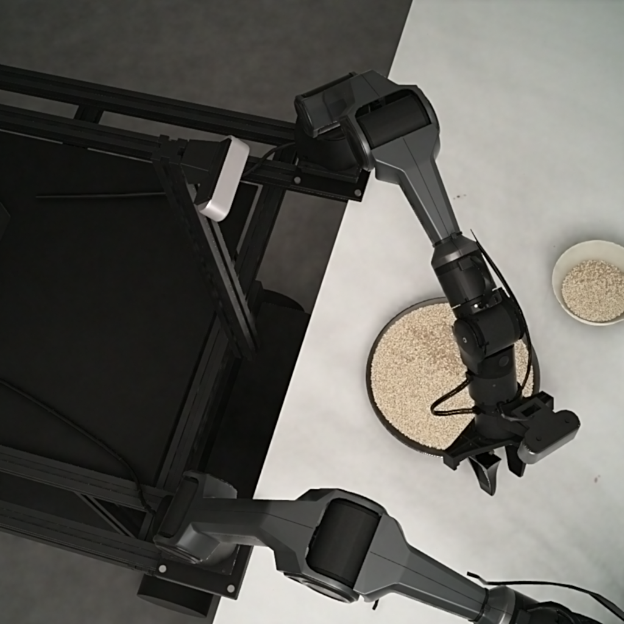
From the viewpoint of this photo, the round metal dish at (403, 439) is 1.5 m away.
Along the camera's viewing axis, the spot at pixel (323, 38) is 2.7 m out.
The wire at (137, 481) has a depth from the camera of 1.5 m.
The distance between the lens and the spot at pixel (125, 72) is 2.7 m.
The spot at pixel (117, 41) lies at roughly 2.8 m from the camera.
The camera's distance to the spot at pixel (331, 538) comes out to 1.1 m.
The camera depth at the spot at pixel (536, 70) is 1.7 m.
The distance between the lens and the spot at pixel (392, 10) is 2.7 m.
